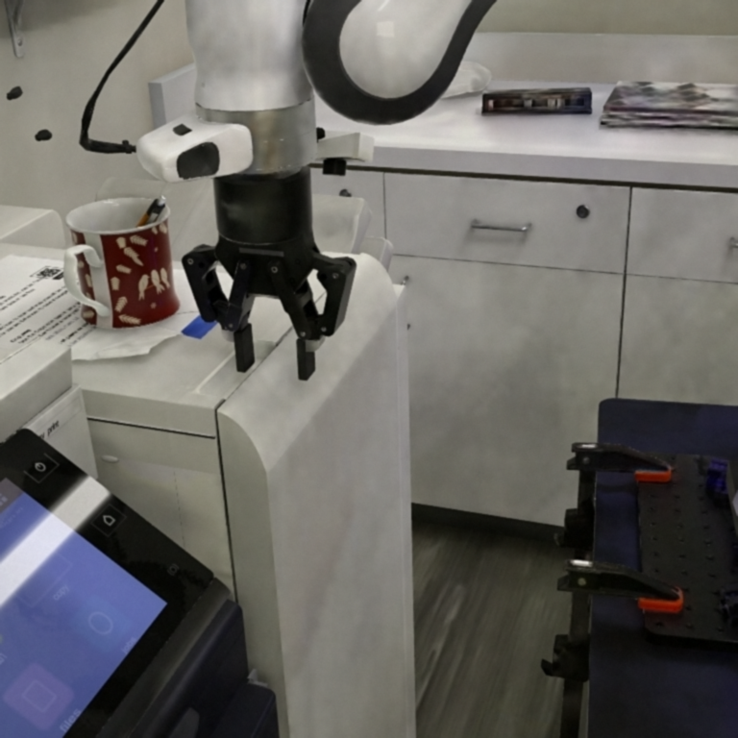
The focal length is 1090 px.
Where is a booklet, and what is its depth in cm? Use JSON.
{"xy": [643, 99], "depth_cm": 207.1}
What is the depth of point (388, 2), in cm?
65.7
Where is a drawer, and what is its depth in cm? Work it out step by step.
Position in the image: (506, 225)
Edges: (385, 215), (627, 230)
Size in the image = √((627 - 385)² + (230 - 215)²) = 242 px
Physical size ≈ 44.4 cm
Distance = focal length · physical size / size in the image = 1090 · 44.4 / 242 = 200.0 cm
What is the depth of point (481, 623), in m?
2.105
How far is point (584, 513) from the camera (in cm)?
118.3
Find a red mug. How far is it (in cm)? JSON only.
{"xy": [111, 244], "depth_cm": 93.8}
